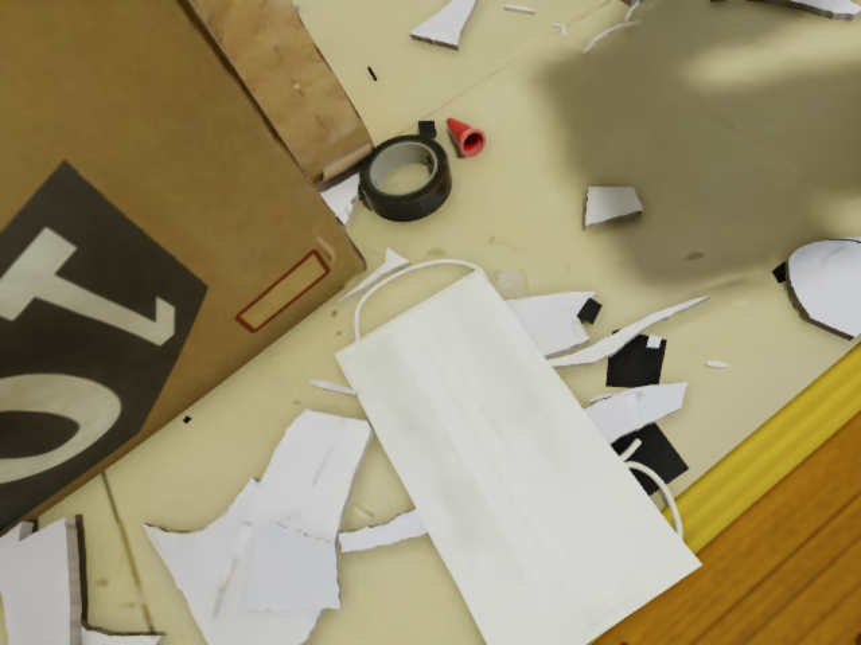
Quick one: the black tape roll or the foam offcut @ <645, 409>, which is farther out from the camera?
The black tape roll

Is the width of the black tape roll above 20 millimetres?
Yes

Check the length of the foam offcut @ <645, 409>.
48 millimetres

